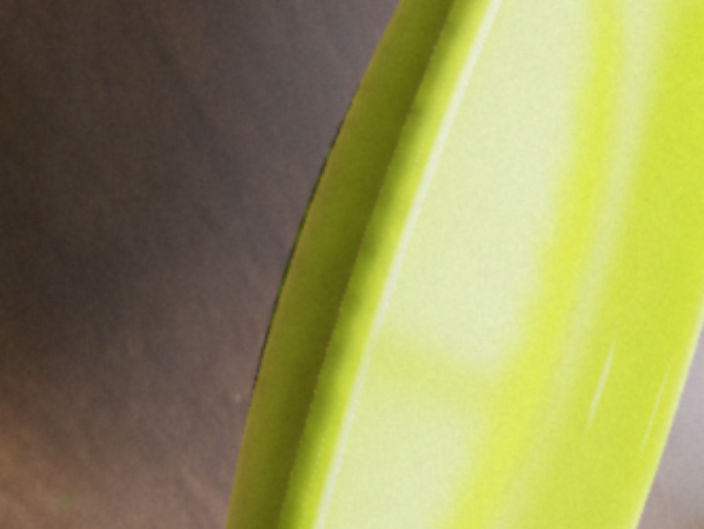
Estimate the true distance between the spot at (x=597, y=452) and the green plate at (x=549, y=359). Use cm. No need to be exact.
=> The distance is about 2 cm.
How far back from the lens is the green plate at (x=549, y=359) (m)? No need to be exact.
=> That's 0.19 m.
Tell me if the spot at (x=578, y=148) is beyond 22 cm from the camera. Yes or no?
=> No.
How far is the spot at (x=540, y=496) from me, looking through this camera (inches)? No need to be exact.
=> Its depth is about 8 in.
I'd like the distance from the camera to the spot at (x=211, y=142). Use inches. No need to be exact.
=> The spot at (x=211, y=142) sits about 7 in away.
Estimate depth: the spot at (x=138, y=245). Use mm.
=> Looks like 172 mm.
